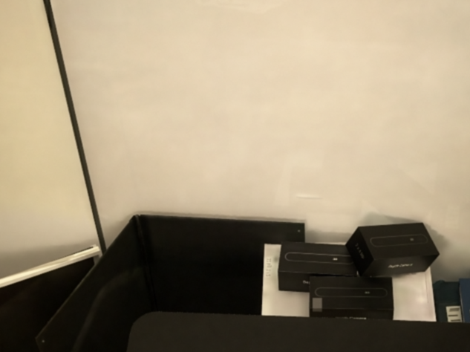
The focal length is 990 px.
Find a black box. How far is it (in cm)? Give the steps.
Pixel: (393, 255)
Endpoints: (349, 253), (435, 245)
Size in pixels = √((435 - 349)² + (253 - 245)²) = 86 px
True size ≈ 21.9 cm
Depth = focal length × true size / size in pixels = 990 × 21.9 / 86 = 252.1 cm
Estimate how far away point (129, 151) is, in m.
2.489
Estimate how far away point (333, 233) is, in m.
2.603
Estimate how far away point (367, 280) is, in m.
2.411
